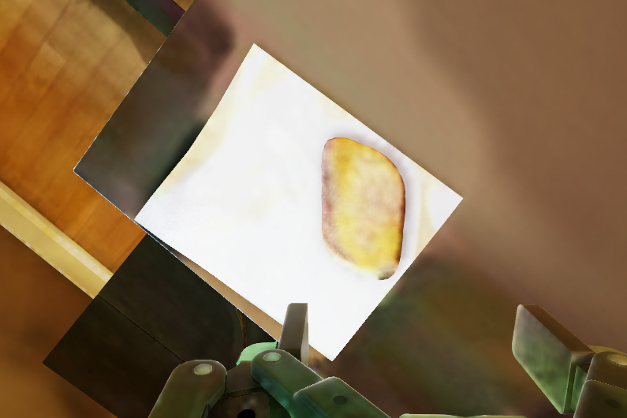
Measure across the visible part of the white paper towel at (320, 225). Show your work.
Actual size ≈ 18.5 cm
Edges: (198, 135), (397, 281)
Size in pixels = √((397 - 198)² + (281 - 135)²) = 247 px
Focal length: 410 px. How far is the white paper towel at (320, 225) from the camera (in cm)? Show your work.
Distance = focal length · actual size / size in pixels = 410 · 18.5 / 247 = 30.7 cm
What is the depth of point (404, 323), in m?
0.335
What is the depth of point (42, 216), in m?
1.089
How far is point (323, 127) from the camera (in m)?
0.290
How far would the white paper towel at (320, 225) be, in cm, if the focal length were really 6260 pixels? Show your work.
Distance = focal length · actual size / size in pixels = 6260 · 18.5 / 247 = 468.9 cm
